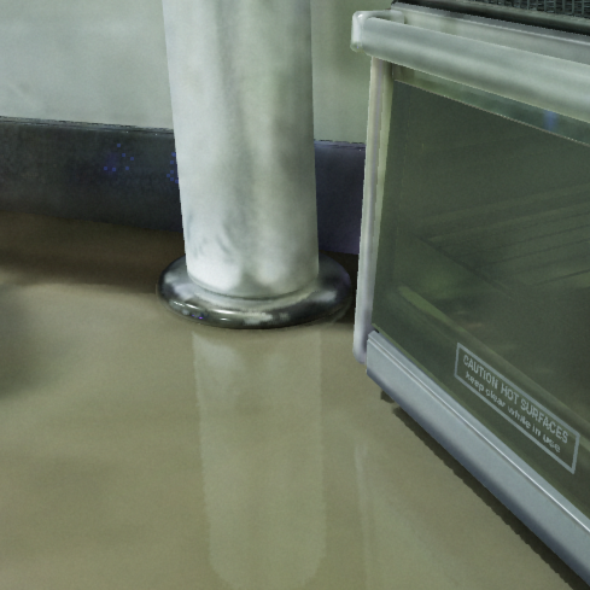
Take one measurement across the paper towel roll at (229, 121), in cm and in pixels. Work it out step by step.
Physical size ≈ 11.7 cm
Edges: (174, 123), (313, 119)
Size in pixels = √((313 - 174)² + (123 - 119)²) = 139 px
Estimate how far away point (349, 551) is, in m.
0.475
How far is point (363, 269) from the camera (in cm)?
57.8
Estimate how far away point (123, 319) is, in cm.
74.8
